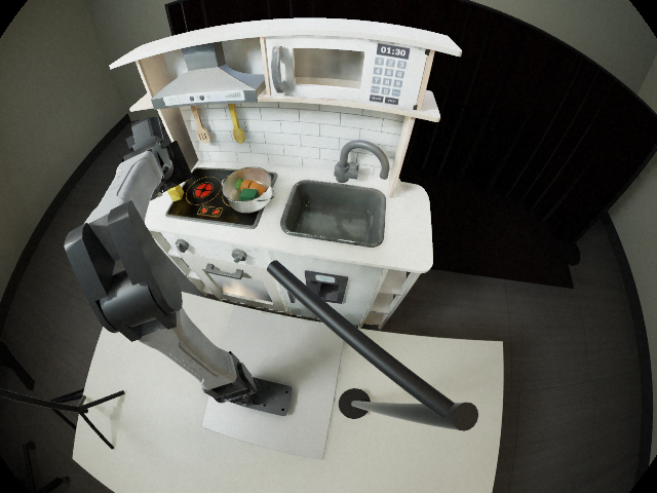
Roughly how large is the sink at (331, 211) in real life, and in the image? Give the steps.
Real size ≈ 24.1 cm
Opposite edges: (285, 204), (384, 219)
Size in pixels = √((384 − 285)² + (219 − 204)²) = 100 px
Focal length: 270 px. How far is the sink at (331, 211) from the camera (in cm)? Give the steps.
Depth = focal length × real size ÷ size in pixels = 270 × 24.1 ÷ 100 = 65.1 cm
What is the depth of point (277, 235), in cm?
59.7
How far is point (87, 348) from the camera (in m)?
0.897
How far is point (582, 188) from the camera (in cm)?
102.5
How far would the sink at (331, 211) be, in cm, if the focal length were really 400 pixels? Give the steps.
Depth = focal length × real size ÷ size in pixels = 400 × 24.1 ÷ 100 = 96.4 cm
